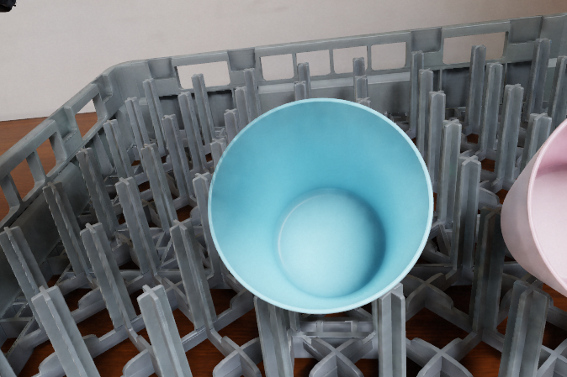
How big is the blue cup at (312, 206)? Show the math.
True size ≈ 7.8 cm
Endpoints: (207, 206), (433, 206)
Size in the image = 433 − 207 = 226 px
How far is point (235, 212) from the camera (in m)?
0.202
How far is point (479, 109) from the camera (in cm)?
47.3
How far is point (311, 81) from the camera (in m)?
0.540
